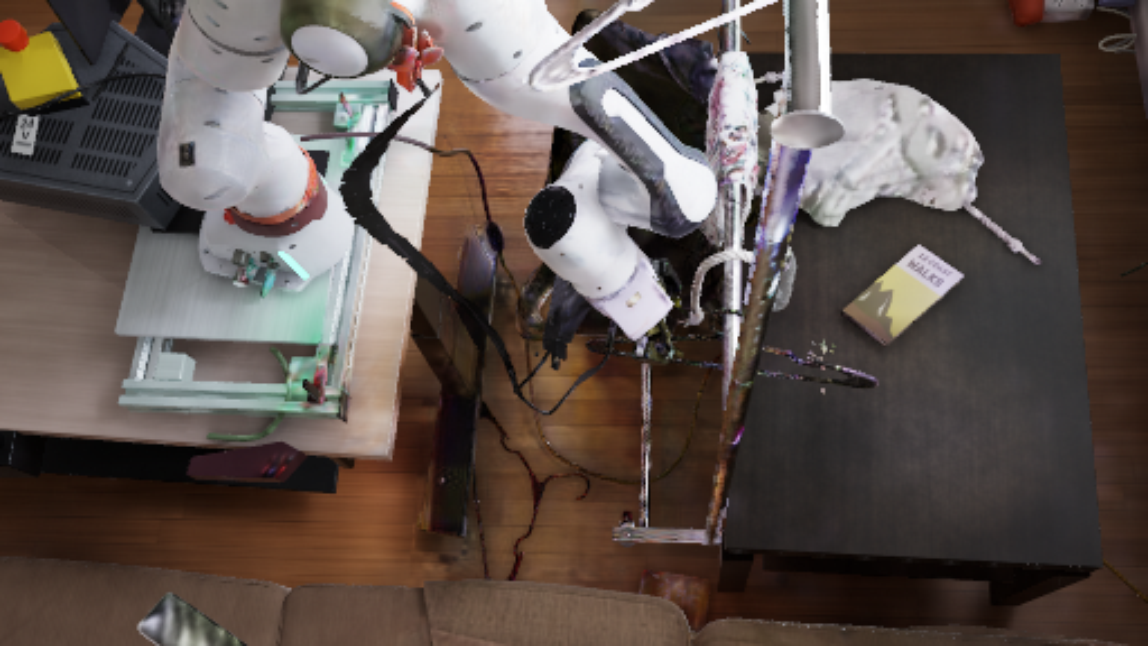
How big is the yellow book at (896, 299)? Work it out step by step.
Actual size ≈ 17.8 cm
Endpoints: (863, 329), (941, 260)
Apparent size = √((941 − 863)² + (329 − 260)²) = 104 px
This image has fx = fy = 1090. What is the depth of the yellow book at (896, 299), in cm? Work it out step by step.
Depth = focal length × actual size ÷ apparent size = 1090 × 17.8 ÷ 104 = 186.6 cm
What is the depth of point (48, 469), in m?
2.166
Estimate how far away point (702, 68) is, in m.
1.602
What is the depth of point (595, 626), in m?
1.649
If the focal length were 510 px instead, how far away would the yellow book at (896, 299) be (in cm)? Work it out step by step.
Depth = focal length × actual size ÷ apparent size = 510 × 17.8 ÷ 104 = 87.3 cm
